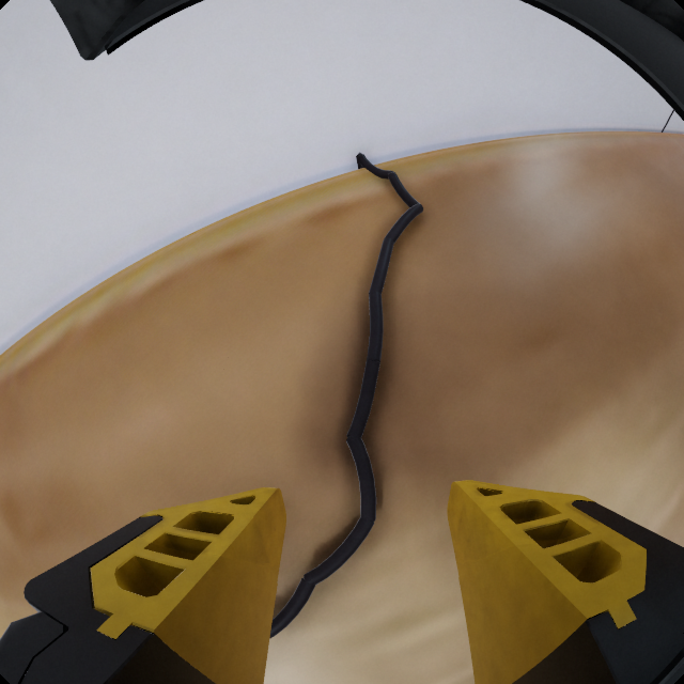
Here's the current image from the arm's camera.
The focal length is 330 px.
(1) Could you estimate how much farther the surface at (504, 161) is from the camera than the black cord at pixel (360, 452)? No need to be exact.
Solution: 0.08 meters
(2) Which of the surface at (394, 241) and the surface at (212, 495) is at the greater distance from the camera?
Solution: The surface at (394, 241)
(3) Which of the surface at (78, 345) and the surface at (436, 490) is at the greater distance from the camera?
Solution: The surface at (78, 345)
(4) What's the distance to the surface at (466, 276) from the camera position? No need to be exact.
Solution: 0.17 meters
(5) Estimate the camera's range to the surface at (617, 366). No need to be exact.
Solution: 0.14 meters
